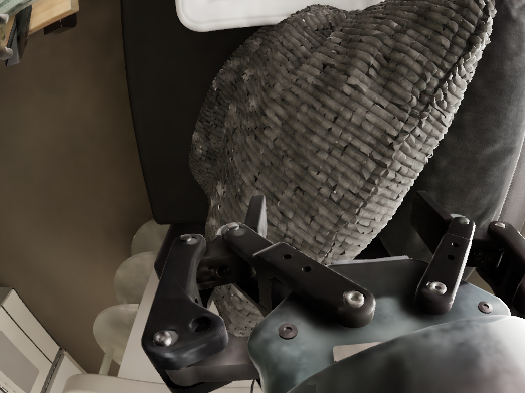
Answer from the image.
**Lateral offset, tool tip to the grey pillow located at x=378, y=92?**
Right by 61 mm

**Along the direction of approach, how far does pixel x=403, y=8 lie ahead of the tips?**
Roughly 155 mm

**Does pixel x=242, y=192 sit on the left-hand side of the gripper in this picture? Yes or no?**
Yes

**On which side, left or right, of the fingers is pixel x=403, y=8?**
Right

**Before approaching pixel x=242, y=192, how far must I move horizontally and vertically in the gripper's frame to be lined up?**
Left by 89 mm / down by 77 mm

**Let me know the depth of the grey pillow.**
Roughly 268 mm

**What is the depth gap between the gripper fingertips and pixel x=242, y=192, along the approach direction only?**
Roughly 188 mm

